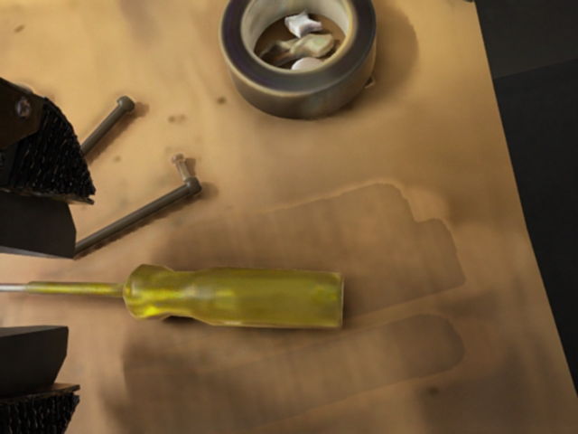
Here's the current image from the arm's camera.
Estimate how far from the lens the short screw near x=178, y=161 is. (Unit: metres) About 0.228 meters from the camera.
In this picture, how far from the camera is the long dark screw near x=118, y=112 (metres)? Around 0.236 meters.
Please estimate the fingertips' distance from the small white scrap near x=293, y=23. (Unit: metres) About 0.128 meters.
